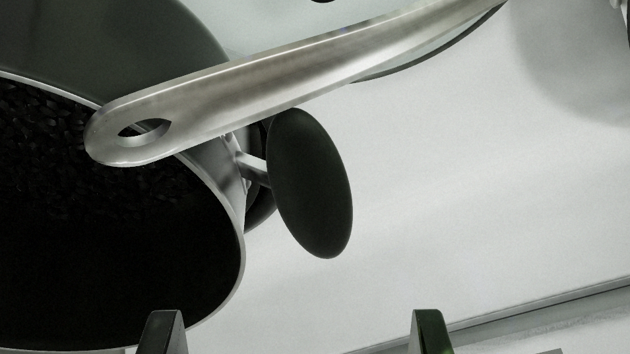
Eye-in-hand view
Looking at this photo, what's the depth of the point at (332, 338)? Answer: 430 mm.
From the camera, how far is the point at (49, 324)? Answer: 344 mm.
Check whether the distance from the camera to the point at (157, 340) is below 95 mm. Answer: No.
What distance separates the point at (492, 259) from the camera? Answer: 394 mm.
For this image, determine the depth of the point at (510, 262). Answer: 387 mm.
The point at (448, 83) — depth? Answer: 346 mm.
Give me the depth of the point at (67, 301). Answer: 356 mm.
